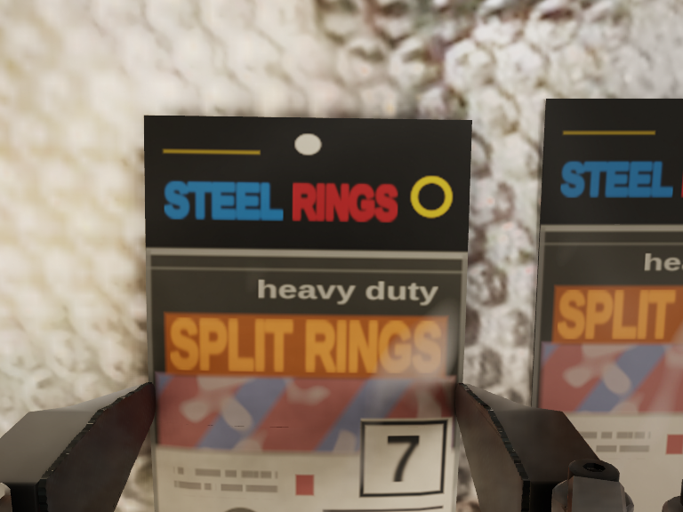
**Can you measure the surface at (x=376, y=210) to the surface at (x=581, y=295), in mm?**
52 mm

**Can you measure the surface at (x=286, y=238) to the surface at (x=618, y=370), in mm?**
82 mm

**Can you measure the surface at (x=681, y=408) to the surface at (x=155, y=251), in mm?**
125 mm

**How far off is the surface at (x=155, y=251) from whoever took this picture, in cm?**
15.7 cm

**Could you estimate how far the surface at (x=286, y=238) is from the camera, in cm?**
15.7 cm

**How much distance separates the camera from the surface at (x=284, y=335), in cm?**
15.9 cm

